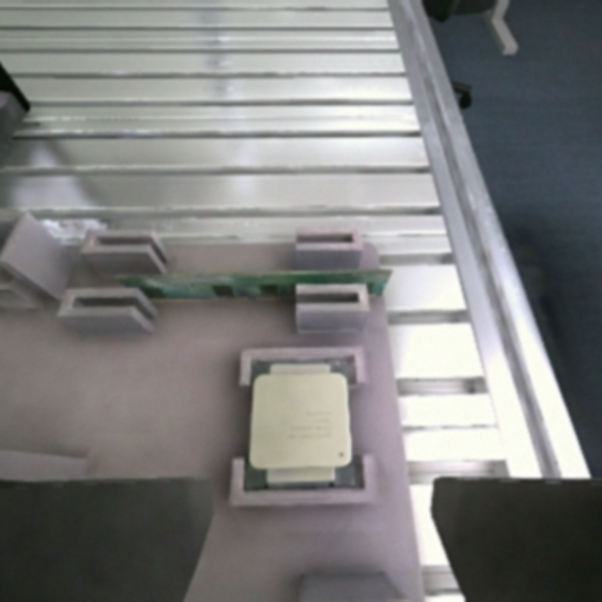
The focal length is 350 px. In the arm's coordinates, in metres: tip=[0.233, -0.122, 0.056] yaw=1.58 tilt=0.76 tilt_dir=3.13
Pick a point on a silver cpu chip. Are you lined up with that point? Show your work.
Silver cpu chip: at (278, 452)
Spot straight below the gripper: (317, 490)
Offset right in the image ≈ -0.016 m
Offset up in the image ≈ 0.014 m
Image right, in the arm's axes = (cos(yaw), sin(yaw)) = (cos(1.58), sin(1.58)) = (-0.009, 1.000)
Image up, in the arm's axes = (-sin(yaw), cos(yaw)) = (-1.000, -0.009)
Move = offset right × image right + offset up × image up = -0.016 × (-0.009, 1.000) + 0.014 × (-1.000, -0.009) = (-0.014, -0.016) m
Target = tip + move = (0.233, -0.122) + (-0.014, -0.016) = (0.219, -0.138) m
Length of the move = √((-0.014)² + (-0.016)²) = 0.021 m
Lined up (within 0.02 m)? 0.021 ≥ 0.02, so no
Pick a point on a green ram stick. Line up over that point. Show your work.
Green ram stick: at (270, 283)
Spot straight below the gripper: (317, 490)
Offset right in the image ≈ -0.023 m
Offset up in the image ≈ 0.093 m
Image right, in the arm's axes = (cos(yaw), sin(yaw)) = (cos(1.58), sin(1.58)) = (-0.009, 1.000)
Image up, in the arm's axes = (-sin(yaw), cos(yaw)) = (-1.000, -0.009)
Move = offset right × image right + offset up × image up = -0.023 × (-0.009, 1.000) + 0.093 × (-1.000, -0.009) = (-0.093, -0.024) m
Target = tip + move = (0.233, -0.122) + (-0.093, -0.024) = (0.140, -0.146) m
Length of the move = √((-0.093)² + (-0.024)²) = 0.096 m
Lined up already (within 0.02 m)? 0.096 ≥ 0.02, so no
